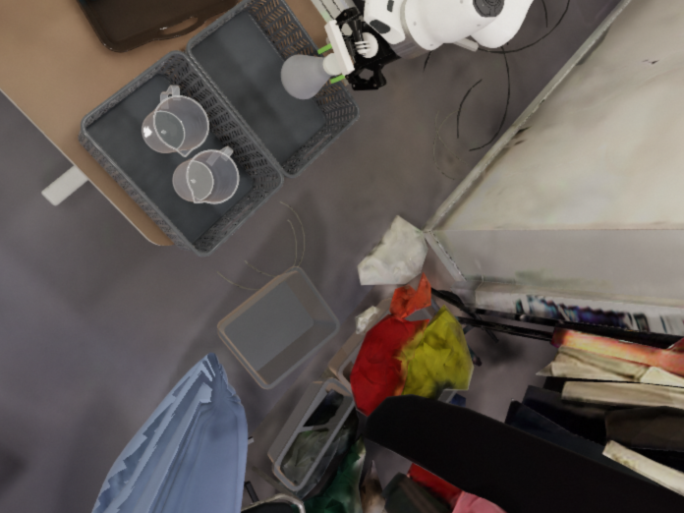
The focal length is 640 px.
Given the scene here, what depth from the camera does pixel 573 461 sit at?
1.512 m

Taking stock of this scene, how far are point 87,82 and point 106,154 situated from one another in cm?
19.1

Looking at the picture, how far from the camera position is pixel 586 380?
6.496ft

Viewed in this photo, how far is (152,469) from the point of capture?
1.382m

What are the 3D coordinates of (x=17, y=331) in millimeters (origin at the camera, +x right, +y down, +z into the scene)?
(-927, 214, 1942)

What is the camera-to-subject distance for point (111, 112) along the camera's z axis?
1193mm

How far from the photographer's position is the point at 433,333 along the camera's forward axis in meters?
2.386

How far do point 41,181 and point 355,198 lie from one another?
3.501 ft

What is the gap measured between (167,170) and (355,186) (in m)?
1.303

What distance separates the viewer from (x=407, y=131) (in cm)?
260.1

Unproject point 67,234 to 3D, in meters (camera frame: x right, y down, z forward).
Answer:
(-0.815, -0.068, 1.998)

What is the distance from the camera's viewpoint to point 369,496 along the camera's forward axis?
247.9cm

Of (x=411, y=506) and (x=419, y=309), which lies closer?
(x=411, y=506)

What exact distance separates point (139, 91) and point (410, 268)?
147.3 centimetres

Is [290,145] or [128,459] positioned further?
[128,459]

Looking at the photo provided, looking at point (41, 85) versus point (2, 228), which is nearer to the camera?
point (41, 85)

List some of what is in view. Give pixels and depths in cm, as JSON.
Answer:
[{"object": "measuring jug", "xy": [179, 129], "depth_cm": 125.0}, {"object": "grey plastic basket", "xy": [145, 171], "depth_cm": 122.5}, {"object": "conical flask", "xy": [313, 74], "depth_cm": 116.7}]

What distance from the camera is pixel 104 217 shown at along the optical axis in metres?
2.047
